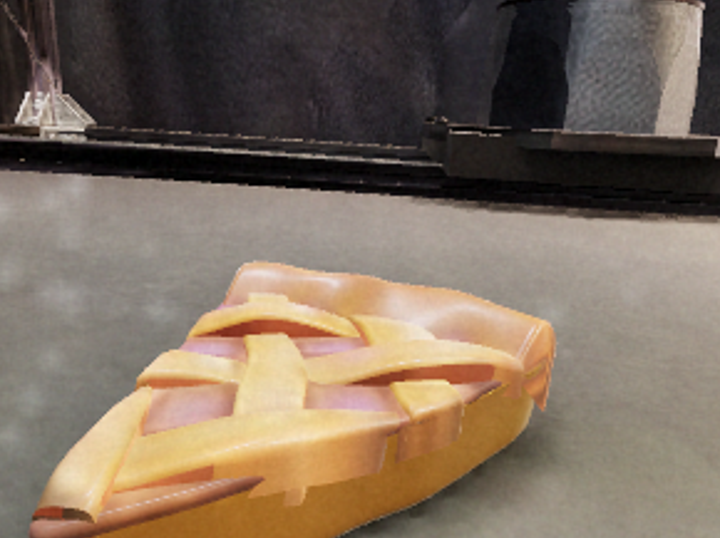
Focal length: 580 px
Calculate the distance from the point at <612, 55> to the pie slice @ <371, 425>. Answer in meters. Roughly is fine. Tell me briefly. 0.33m or so.
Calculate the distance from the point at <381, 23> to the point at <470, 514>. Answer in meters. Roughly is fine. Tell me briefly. 0.59m or so.
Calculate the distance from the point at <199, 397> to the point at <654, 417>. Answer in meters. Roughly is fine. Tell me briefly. 0.08m or so.
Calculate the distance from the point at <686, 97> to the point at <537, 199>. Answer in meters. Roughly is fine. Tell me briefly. 0.11m or so.
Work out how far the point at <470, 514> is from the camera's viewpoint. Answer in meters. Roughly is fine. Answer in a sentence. I'd estimate 0.07m.
